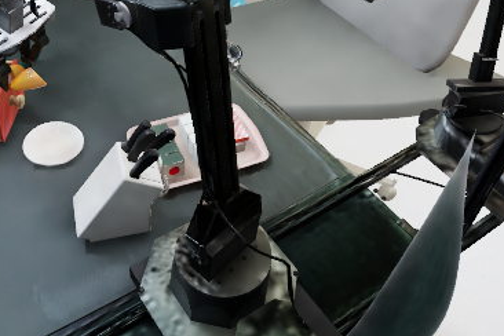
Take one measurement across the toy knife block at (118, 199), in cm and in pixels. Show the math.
True size ≈ 11.1 cm
Edge pixels: (85, 182), (150, 217)
Apparent size = √((150 - 85)² + (217 - 182)²) = 74 px
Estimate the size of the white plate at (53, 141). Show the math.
True size ≈ 10.0 cm
Edge pixels: (23, 143), (83, 143)
Apparent size = 83 - 23 = 60 px
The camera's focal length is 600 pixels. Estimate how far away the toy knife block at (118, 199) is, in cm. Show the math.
Distance from the camera = focal length · true size / apparent size = 600 · 11.1 / 74 = 90.0 cm
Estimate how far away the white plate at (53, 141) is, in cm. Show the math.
Distance from the camera = focal length · true size / apparent size = 600 · 10.0 / 60 = 100.0 cm
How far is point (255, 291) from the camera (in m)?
0.730
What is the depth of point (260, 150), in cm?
102.2
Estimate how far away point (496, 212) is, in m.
0.939
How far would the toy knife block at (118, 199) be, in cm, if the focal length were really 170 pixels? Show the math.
Distance from the camera = focal length · true size / apparent size = 170 · 11.1 / 74 = 25.5 cm
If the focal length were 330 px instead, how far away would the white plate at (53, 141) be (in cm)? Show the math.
Distance from the camera = focal length · true size / apparent size = 330 · 10.0 / 60 = 55.0 cm
